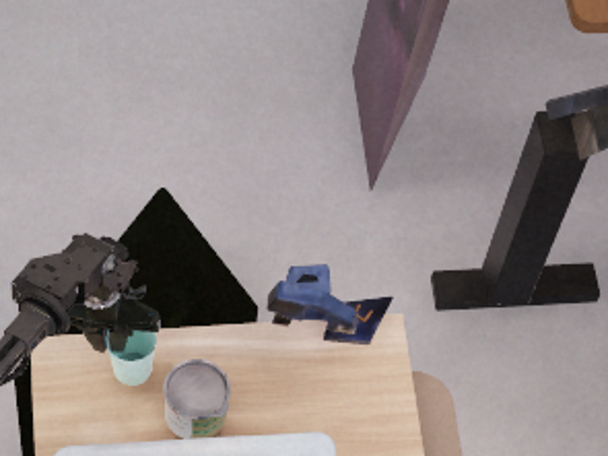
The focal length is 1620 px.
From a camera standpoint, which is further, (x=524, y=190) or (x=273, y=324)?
(x=524, y=190)

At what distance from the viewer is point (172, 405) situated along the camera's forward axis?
62.18 inches

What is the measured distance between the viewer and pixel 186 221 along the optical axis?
2.337 meters

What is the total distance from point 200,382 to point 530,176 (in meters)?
0.785

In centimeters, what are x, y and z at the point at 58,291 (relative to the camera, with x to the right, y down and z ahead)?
(-21.1, 5.5, 139.2)

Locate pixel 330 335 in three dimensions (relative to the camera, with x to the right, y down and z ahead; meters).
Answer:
(0.028, 0.112, 1.688)

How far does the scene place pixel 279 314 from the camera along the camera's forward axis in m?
1.664

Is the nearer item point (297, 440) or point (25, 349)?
point (25, 349)

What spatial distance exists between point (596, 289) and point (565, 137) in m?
0.440

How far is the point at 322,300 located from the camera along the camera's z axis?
1635 mm

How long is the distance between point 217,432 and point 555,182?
2.569ft

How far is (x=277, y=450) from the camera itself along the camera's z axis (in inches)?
60.45

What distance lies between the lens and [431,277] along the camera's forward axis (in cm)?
254.1

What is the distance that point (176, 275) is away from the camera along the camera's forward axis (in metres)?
2.290

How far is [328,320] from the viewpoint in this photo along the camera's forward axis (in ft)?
5.444

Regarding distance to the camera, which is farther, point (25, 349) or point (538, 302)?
point (538, 302)

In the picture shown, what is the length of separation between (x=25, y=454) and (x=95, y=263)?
0.787m
